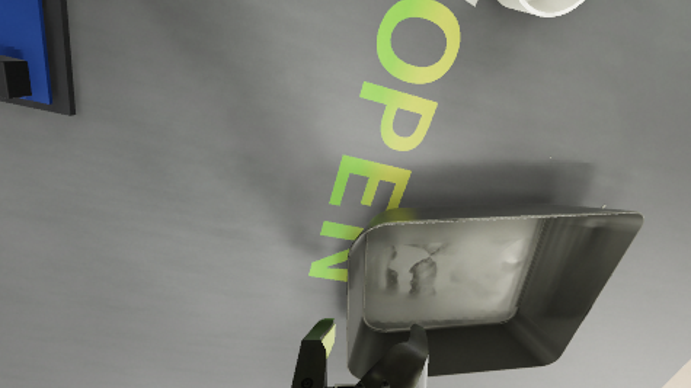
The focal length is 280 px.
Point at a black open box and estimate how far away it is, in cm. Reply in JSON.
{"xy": [543, 271], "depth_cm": 18.4}
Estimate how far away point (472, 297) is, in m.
0.195
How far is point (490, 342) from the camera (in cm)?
19.5
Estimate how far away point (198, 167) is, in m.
0.144
